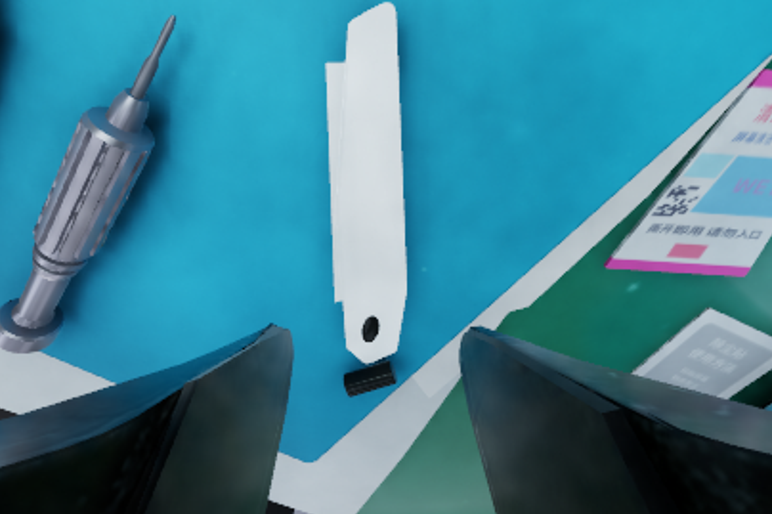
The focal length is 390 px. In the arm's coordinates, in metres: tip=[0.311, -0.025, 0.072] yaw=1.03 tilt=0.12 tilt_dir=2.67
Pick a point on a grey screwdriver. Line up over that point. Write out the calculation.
Grey screwdriver: at (79, 184)
Where the gripper would land: (372, 265)
Offset right in the picture ≈ -0.071 m
Offset up in the picture ≈ 0.031 m
Picture right, in the arm's axes = (cos(yaw), sin(yaw)) = (cos(1.03), sin(1.03)) = (0.515, 0.857)
Picture up, in the arm's axes = (-sin(yaw), cos(yaw)) = (-0.857, 0.515)
Move = offset right · picture right + offset up · picture up = -0.071 · (0.515, 0.857) + 0.031 · (-0.857, 0.515) = (-0.063, -0.045) m
New position = tip + move = (0.311, -0.025) + (-0.063, -0.045) = (0.248, -0.070) m
Distance to move = √((-0.063)² + (-0.045)²) = 0.077 m
Lined up before the move (within 0.02 m)? 0.077 ≥ 0.02, so no
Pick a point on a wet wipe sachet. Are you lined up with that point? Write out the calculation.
Wet wipe sachet: at (742, 167)
Where the gripper would land: (372, 265)
Offset right in the picture ≈ 0.101 m
Offset up in the picture ≈ 0.030 m
Picture right, in the arm's axes = (cos(yaw), sin(yaw)) = (cos(1.03), sin(1.03)) = (0.515, 0.857)
Picture up, in the arm's axes = (-sin(yaw), cos(yaw)) = (-0.857, 0.515)
Move = offset right · picture right + offset up · picture up = 0.101 · (0.515, 0.857) + 0.030 · (-0.857, 0.515) = (0.026, 0.102) m
New position = tip + move = (0.311, -0.025) + (0.026, 0.102) = (0.337, 0.077) m
Distance to move = √(0.026² + 0.102²) = 0.105 m
Lined up (within 0.02 m)? 0.105 ≥ 0.02, so no
